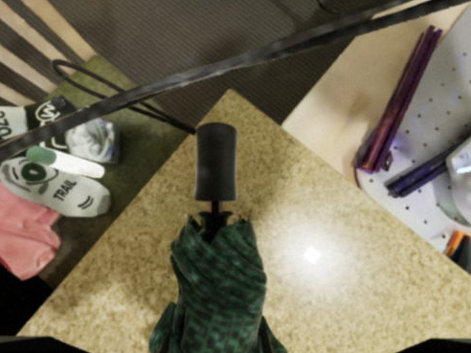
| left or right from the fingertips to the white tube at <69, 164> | Left |
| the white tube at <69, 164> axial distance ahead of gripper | 0.187 metres |
